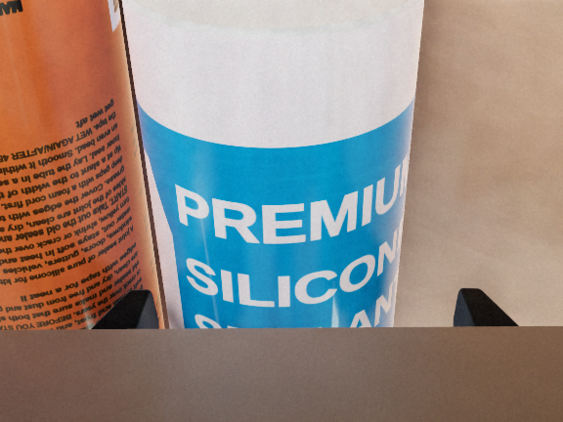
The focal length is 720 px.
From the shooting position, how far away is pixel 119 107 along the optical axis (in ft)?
0.437

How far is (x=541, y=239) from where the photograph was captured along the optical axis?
160 millimetres

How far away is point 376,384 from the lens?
0.095ft

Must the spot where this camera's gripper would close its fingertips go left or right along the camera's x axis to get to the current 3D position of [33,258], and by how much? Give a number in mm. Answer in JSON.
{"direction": "left", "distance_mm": 50}

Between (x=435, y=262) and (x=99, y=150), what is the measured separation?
8.2 cm

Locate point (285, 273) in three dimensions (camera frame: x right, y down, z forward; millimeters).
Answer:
(1, 10, 118)

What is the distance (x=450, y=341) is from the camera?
3.3 cm

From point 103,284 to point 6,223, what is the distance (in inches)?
0.97

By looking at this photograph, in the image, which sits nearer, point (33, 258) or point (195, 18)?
point (195, 18)

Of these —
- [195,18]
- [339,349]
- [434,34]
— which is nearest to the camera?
[339,349]

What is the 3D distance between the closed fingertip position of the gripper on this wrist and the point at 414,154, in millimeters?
39

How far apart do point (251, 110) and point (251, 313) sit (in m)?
0.039

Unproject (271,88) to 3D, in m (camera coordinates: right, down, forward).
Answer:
(-0.001, -0.017, 0.099)

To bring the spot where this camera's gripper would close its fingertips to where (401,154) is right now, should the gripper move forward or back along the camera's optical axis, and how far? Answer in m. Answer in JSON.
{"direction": "back", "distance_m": 0.029}

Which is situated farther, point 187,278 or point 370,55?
point 187,278

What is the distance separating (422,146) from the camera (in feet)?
0.501

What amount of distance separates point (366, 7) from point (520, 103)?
0.185 ft

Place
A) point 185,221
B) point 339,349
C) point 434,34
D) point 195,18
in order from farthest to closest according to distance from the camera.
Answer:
point 434,34 > point 185,221 > point 195,18 > point 339,349

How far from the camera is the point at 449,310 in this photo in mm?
177

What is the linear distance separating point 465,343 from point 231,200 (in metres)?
0.080

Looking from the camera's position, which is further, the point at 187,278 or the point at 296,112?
the point at 187,278

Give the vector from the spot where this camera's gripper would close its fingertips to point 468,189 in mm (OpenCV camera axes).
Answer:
(35, -23, 8)

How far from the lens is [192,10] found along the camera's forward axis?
0.099 metres

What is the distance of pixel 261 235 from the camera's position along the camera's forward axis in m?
0.114

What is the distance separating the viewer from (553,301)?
0.553ft

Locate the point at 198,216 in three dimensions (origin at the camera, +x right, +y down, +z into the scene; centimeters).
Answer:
(-1.3, 0.1, 11.6)

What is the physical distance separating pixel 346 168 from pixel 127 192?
51mm
